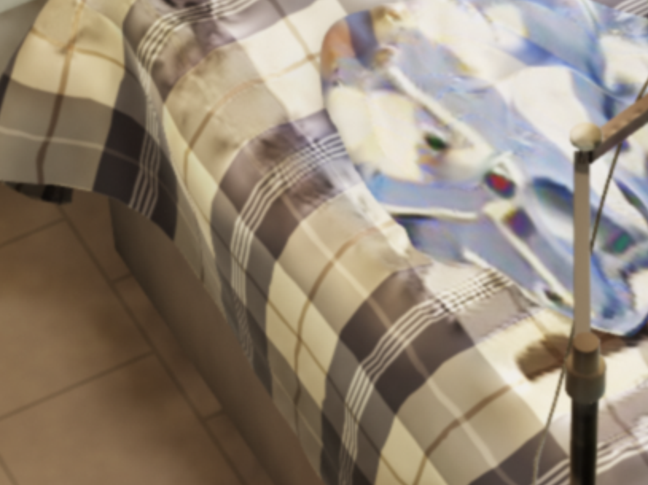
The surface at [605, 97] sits 497 cm from the camera.
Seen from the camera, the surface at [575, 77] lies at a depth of 497 cm.
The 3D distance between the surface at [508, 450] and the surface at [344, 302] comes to 34 cm.
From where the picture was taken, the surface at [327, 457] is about 503 cm away.
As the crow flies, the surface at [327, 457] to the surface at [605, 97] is 62 cm.
